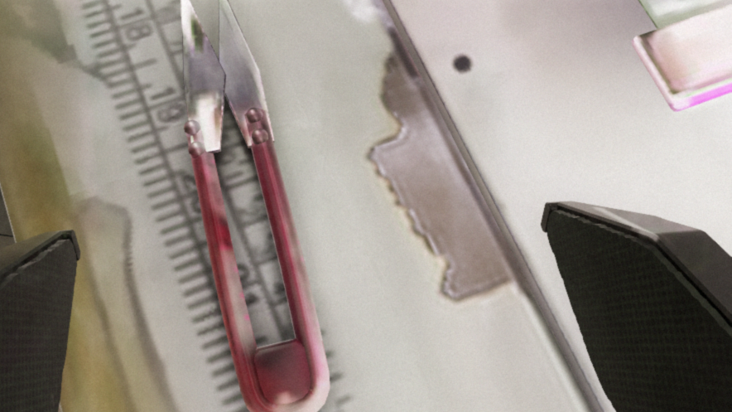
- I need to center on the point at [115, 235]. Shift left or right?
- Aligning the TCP with the point at [115, 235] requires a shift to the left.
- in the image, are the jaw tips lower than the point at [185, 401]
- No.
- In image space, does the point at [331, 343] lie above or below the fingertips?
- In the 2D image, the point at [331, 343] is below the fingertips.
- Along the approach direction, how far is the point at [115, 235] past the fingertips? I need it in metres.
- Only counting the approach direction, the point at [115, 235] is forward of the fingertip plane by 0.030 metres.
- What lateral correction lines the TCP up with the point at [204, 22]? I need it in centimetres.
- The left-right offset of the point at [204, 22] with respect to the end effector is 2.4 centimetres to the left.
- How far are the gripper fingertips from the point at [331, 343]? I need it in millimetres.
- The gap from the gripper tips to the point at [331, 343] is around 36 millimetres.
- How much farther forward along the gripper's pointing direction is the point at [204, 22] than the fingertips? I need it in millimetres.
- Counting only the direction the gripper points, the point at [204, 22] is ahead of the jaw tips by 76 millimetres.
